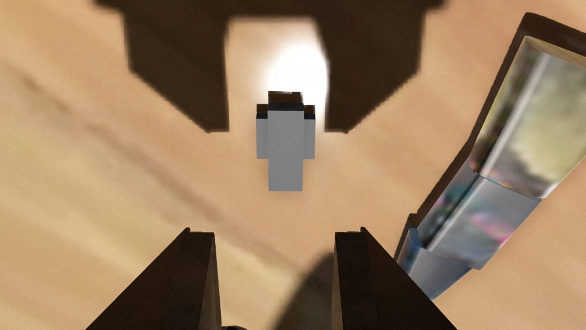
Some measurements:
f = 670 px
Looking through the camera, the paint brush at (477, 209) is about 17.5 centimetres away.
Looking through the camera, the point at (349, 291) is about 12.0 centimetres away.
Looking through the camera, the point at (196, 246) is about 13.0 centimetres away.
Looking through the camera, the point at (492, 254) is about 18.4 centimetres away.
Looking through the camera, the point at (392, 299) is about 11.9 centimetres away.
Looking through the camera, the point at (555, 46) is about 16.1 centimetres away.
